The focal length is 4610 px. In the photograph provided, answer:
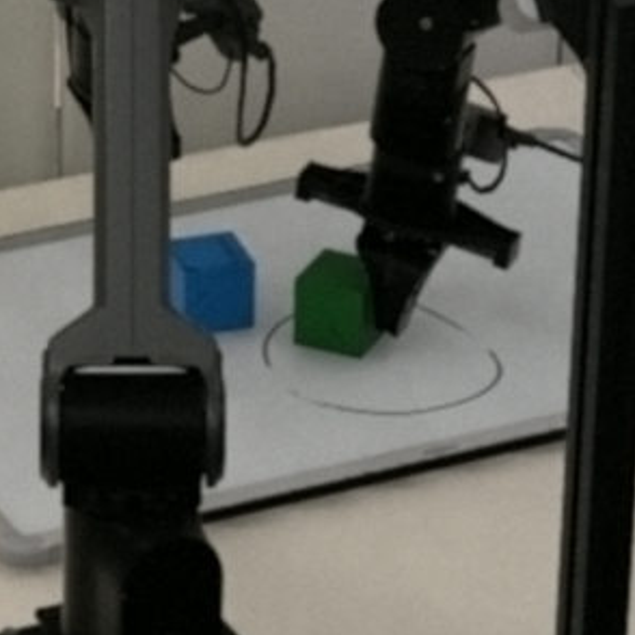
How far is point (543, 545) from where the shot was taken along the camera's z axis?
2.74 meters

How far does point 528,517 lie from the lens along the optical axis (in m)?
2.77

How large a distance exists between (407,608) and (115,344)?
0.35 m

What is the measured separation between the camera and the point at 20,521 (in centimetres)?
272.3

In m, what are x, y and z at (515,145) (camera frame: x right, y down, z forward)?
(0.124, -0.108, 2.903)

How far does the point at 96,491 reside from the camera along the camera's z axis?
2399 mm

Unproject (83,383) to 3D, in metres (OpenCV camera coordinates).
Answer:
(-0.122, 0.034, 2.394)

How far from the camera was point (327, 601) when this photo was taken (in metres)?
2.68

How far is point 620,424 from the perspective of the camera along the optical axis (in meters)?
2.48

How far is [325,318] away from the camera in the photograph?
290.1 centimetres

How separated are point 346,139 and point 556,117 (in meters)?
0.15

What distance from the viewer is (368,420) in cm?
284.0

